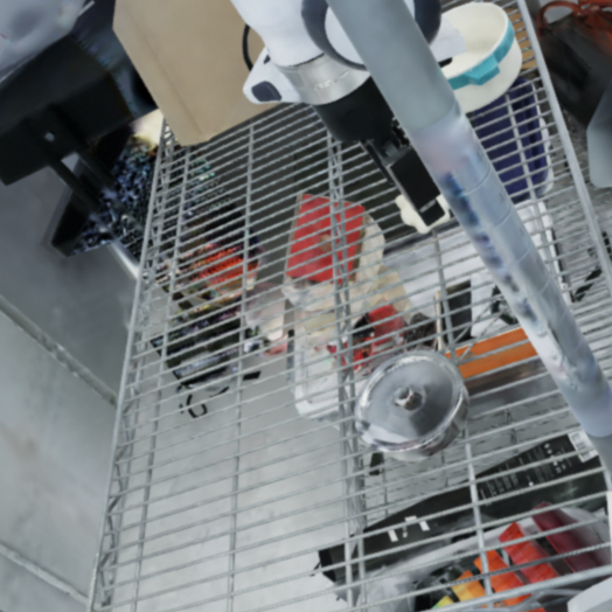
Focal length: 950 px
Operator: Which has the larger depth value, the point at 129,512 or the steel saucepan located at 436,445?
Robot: the point at 129,512
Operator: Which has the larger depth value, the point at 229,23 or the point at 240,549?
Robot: the point at 229,23
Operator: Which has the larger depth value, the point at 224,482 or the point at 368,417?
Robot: the point at 224,482
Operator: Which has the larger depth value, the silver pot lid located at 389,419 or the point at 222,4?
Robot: the point at 222,4
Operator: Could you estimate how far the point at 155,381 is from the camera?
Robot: around 2.21 metres
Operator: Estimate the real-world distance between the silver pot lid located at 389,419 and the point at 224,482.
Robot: around 1.16 metres
